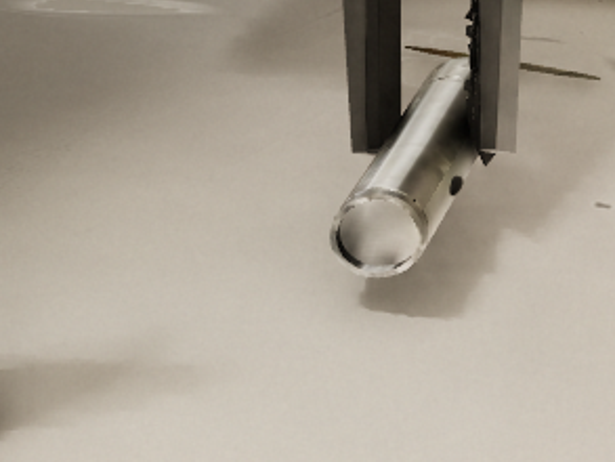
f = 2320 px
[request] What's the depth to the silver metal tube at pixel (x=408, y=215)?
a) 105.2 cm
b) 217.3 cm
c) 24.6 cm
d) 50.9 cm
[reply] d)
[request] Guess how far the spot at (x=609, y=181) is from the lens.
a) 501.7 cm
b) 120.7 cm
c) 246.1 cm
d) 59.2 cm
[reply] d)
[request] Any idea how far the spot at (x=105, y=202) is from the spot at (x=609, y=181)?
a) 22.7 cm
b) 7.4 cm
c) 13.0 cm
[reply] c)
